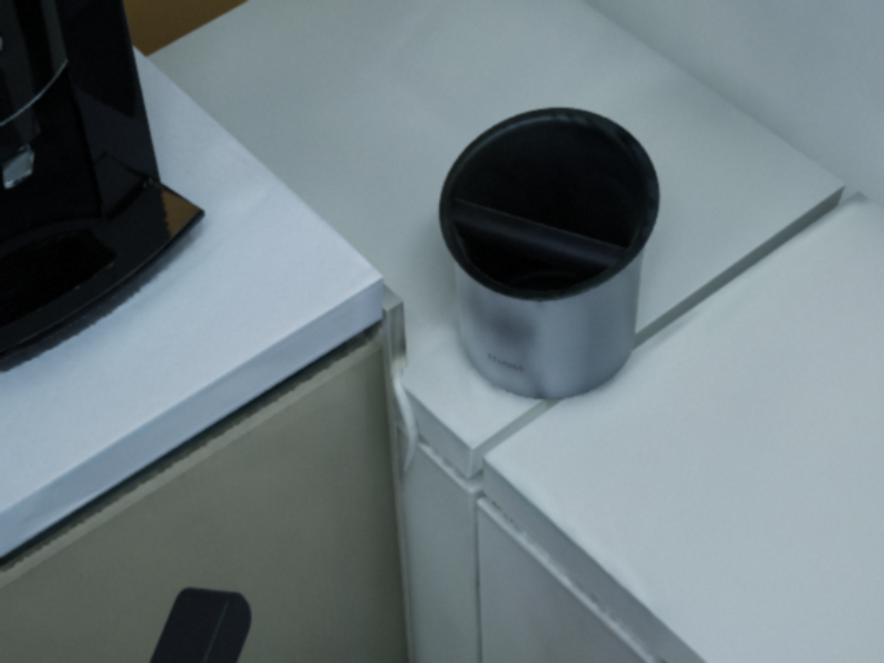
Tell me how far into the scene the container at (535, 178) sits, measured from the camera. Answer in m. Format: JSON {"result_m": 1.64}
Tell me how far into the scene the grey cylindrical container at (504, 350) sits, measured from the camera. Answer in m. Format: JSON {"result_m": 1.60}
Give me the width of the container at (535, 178), please. Answer in m. Format: JSON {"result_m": 0.18}
How far off is the grey cylindrical container at (504, 350) from the container at (535, 178)? Answer in m. Format: JSON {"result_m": 0.15}
